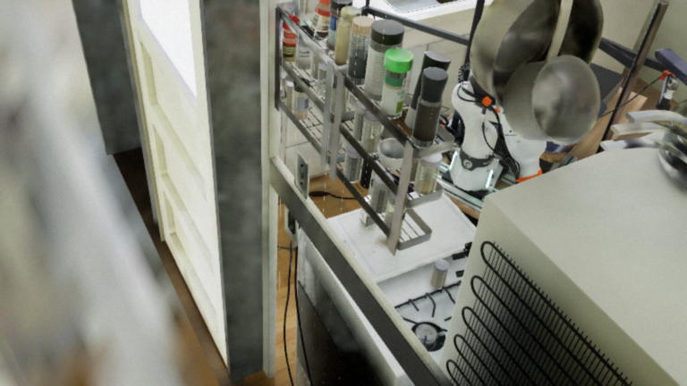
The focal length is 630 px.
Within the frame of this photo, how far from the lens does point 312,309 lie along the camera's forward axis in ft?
6.76

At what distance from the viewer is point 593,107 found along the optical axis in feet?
3.79

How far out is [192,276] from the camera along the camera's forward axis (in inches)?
111.52

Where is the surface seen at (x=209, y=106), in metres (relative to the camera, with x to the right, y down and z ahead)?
(-0.363, -0.235, 1.719)

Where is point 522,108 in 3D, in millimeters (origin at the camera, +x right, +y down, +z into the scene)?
(317, -150, 1119)

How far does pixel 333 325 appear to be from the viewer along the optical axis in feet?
6.29

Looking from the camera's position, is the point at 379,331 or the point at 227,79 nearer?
the point at 379,331

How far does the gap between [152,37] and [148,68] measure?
27.2cm

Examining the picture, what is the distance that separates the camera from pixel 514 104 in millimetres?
1136

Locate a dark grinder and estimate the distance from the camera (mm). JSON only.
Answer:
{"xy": [419, 130], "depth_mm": 1162}

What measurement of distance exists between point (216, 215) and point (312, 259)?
14.01 inches

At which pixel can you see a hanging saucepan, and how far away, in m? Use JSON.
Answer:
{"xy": [544, 110], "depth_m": 1.212}

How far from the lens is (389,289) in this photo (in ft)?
6.15

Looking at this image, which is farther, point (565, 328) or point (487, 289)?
point (487, 289)

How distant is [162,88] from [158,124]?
0.582 ft

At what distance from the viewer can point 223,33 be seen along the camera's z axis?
158.5 centimetres

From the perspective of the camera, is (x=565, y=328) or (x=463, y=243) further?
(x=463, y=243)

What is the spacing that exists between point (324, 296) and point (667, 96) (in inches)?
44.62

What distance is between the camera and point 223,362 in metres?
2.69
